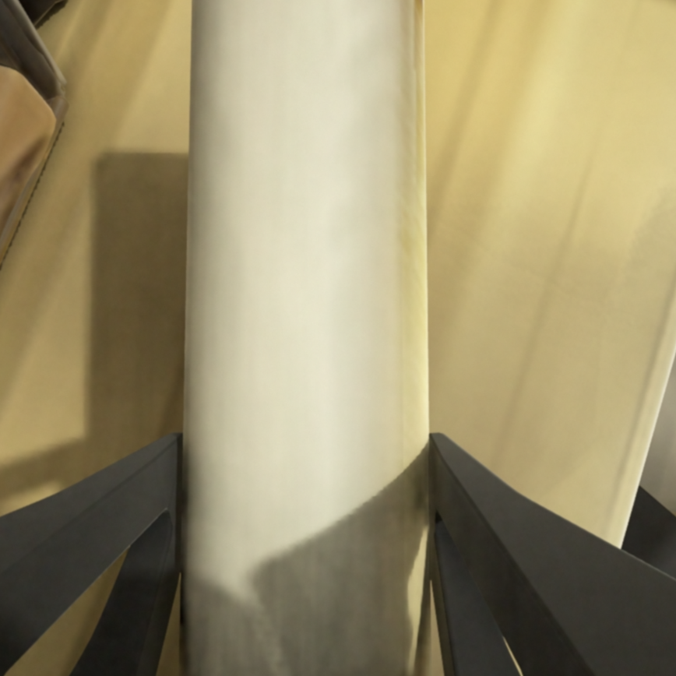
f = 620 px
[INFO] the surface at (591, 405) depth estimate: 22.1 cm
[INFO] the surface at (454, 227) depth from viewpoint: 22.2 cm
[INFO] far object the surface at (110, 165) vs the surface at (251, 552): The surface at (110, 165)
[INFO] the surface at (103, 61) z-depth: 21.5 cm
